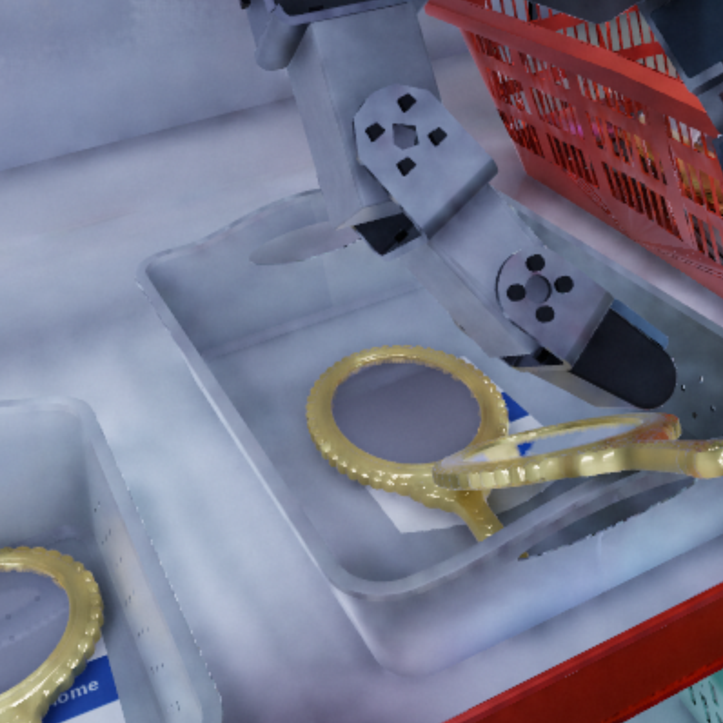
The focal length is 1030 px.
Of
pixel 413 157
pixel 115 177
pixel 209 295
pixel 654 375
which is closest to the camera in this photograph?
pixel 413 157

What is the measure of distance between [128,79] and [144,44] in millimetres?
29

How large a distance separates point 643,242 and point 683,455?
31.7 cm

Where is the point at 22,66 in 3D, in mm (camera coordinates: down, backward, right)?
(-218, -747, -250)

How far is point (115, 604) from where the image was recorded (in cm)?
38.3

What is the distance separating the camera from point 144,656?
35.1cm

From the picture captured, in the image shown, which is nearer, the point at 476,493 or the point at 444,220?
the point at 444,220

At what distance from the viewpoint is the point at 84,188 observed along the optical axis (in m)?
0.728

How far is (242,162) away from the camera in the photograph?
0.738 metres

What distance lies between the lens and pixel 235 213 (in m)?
0.665

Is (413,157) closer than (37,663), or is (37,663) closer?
(413,157)

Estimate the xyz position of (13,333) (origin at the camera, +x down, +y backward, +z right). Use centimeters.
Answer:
(-1.6, -56.4, -19.0)

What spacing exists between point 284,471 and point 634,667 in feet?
0.541

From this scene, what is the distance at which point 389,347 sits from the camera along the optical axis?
1.612 ft

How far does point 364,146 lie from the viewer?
21.5cm

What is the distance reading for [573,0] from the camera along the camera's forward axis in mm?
261

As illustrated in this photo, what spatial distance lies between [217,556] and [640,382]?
8.49 inches
